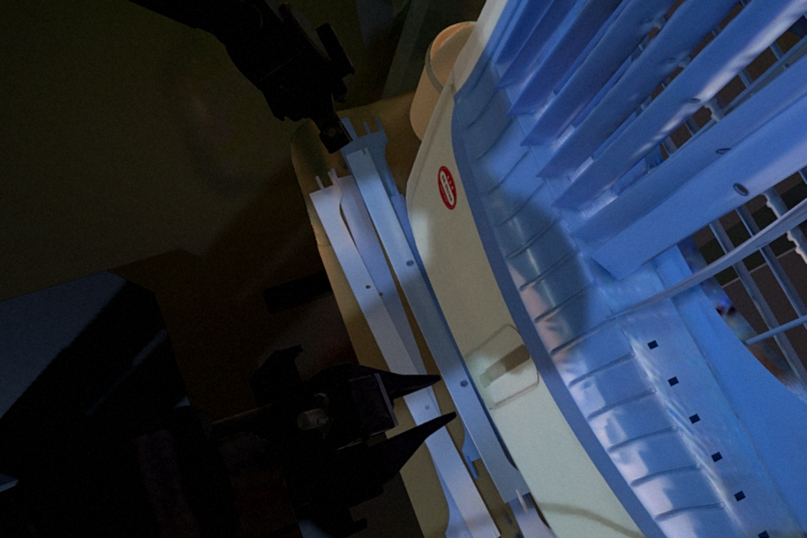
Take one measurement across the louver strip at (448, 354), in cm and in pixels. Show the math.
True size ≈ 46.1 cm
Endpoints: (352, 152), (516, 498)
Size in pixels = √((516 − 352)² + (498 − 152)²) = 383 px
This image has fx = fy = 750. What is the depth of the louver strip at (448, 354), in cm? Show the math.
Distance from the camera = focal length × true size / size in pixels = 750 × 46.1 / 383 = 90.3 cm
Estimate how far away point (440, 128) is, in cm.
75.2
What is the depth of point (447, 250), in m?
0.816
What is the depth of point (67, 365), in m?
1.182
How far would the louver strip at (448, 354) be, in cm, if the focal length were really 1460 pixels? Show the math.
Distance from the camera = focal length × true size / size in pixels = 1460 × 46.1 / 383 = 175.7 cm
